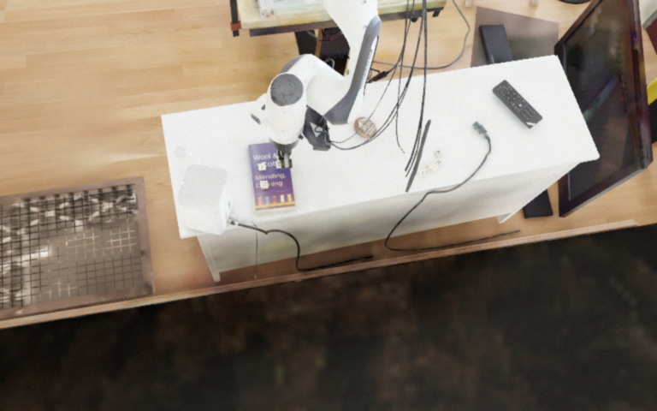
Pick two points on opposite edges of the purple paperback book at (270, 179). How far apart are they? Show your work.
True span: about 19.3 cm
Edges: (267, 143), (274, 212)
Apparent span = sqrt((274 - 267)^2 + (212 - 143)^2) = 69 px
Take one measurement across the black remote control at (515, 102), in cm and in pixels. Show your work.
True span: about 16.2 cm
Edges: (497, 84), (536, 124)
Apparent span = sqrt((536 - 497)^2 + (124 - 84)^2) = 56 px
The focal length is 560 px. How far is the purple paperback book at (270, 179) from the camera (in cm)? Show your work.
Depth = focal length * true span / apparent span = 560 * 19.3 / 69 = 156.6 cm
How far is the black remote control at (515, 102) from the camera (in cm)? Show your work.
Depth = focal length * true span / apparent span = 560 * 16.2 / 56 = 162.0 cm
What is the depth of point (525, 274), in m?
2.16
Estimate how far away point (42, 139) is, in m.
2.14
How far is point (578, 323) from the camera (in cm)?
211.8
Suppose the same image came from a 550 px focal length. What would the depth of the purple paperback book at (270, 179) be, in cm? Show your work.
Depth = focal length * true span / apparent span = 550 * 19.3 / 69 = 153.8 cm
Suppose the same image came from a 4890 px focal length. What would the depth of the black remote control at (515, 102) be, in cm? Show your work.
Depth = focal length * true span / apparent span = 4890 * 16.2 / 56 = 1414.6 cm
